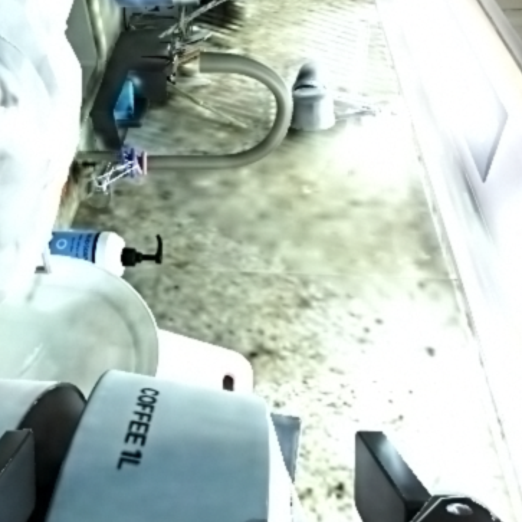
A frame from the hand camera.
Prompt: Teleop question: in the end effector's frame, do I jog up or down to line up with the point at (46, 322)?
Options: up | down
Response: down

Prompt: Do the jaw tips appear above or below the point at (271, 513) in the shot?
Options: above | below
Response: above

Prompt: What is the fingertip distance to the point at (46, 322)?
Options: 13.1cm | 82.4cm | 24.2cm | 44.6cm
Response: 44.6cm

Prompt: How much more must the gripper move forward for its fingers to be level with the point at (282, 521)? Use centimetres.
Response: 0.5cm.

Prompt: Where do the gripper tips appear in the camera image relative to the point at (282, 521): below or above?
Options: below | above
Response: above

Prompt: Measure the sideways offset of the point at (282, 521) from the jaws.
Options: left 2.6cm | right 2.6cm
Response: right 2.6cm

